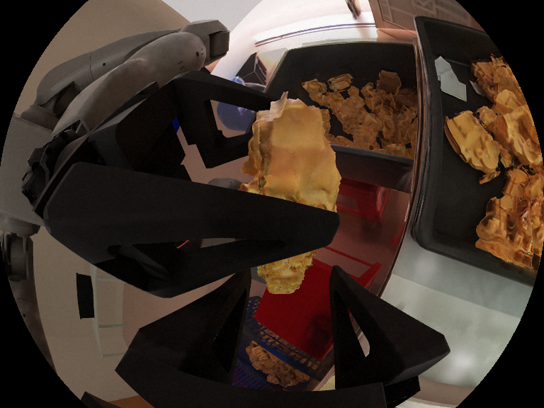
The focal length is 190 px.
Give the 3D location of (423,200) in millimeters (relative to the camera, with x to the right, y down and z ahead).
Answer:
(140, -3, 135)

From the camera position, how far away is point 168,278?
0.204 feet

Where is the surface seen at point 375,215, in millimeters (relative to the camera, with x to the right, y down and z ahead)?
(468, 53, 765)

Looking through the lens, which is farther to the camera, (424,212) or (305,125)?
(424,212)

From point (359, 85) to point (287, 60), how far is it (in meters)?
0.27

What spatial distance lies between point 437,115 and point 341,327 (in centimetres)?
22.3

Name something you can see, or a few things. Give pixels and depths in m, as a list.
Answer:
- red stool (370, 199): 0.610 m
- golden-orange irregular chunk (484, 224): 0.118 m

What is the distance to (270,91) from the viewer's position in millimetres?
513

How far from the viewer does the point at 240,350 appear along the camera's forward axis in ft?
3.52

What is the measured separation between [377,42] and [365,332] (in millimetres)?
629

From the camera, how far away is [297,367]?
0.52 meters

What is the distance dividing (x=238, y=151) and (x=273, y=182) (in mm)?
72

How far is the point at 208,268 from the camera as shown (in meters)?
0.06

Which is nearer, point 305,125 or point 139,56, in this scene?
point 305,125

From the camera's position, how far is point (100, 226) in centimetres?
2.8

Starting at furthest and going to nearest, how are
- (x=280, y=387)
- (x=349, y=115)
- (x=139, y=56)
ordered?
(x=280, y=387)
(x=349, y=115)
(x=139, y=56)

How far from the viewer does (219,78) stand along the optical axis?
0.09 meters

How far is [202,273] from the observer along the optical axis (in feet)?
0.20
